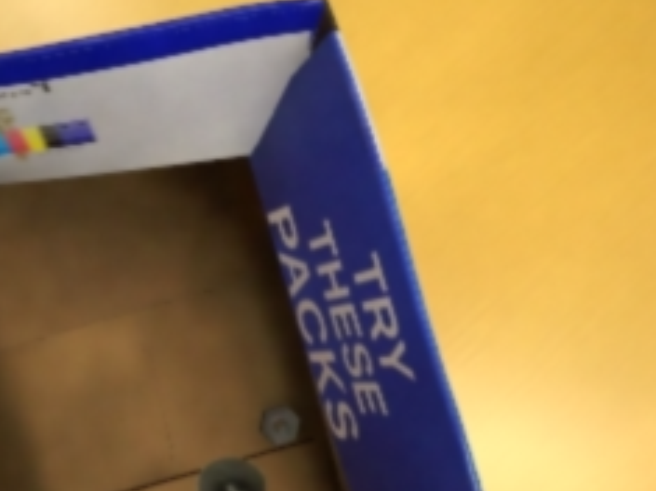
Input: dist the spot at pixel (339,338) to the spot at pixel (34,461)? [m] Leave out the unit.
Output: 0.226
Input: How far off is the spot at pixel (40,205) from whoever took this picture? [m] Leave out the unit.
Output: 0.461
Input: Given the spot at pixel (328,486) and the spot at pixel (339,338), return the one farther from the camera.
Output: spot at pixel (328,486)
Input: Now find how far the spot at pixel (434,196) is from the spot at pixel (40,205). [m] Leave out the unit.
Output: 0.190
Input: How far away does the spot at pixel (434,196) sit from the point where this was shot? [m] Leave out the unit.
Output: 0.501
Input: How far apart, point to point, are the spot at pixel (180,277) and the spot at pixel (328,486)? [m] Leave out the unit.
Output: 0.125
